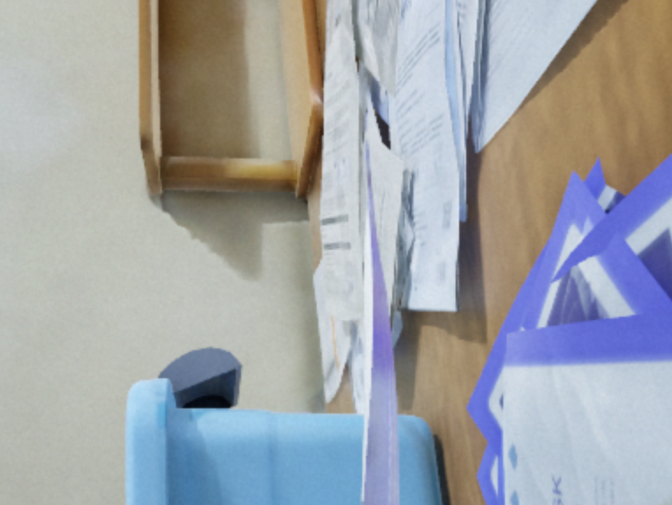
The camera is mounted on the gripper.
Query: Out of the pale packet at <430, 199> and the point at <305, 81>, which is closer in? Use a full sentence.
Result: Of the pale packet at <430, 199> and the point at <305, 81>, the shallower in depth is the pale packet at <430, 199>.
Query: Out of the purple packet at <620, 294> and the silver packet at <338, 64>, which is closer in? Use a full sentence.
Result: Of the purple packet at <620, 294> and the silver packet at <338, 64>, the shallower in depth is the purple packet.
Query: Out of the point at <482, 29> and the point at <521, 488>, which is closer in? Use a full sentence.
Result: Of the point at <482, 29> and the point at <521, 488>, the shallower in depth is the point at <521, 488>.
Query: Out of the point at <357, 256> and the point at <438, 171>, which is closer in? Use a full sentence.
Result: Of the point at <357, 256> and the point at <438, 171>, the shallower in depth is the point at <438, 171>.
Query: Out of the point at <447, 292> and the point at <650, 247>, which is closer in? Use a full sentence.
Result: Of the point at <447, 292> and the point at <650, 247>, the shallower in depth is the point at <650, 247>.
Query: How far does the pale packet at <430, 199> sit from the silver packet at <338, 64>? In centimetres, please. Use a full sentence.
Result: Measured in 3D, the distance from the silver packet at <338, 64> to the pale packet at <430, 199> is 16.4cm.
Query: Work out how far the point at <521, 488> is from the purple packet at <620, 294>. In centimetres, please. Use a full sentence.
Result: The actual distance between the point at <521, 488> and the purple packet at <620, 294> is close to 6.8cm.
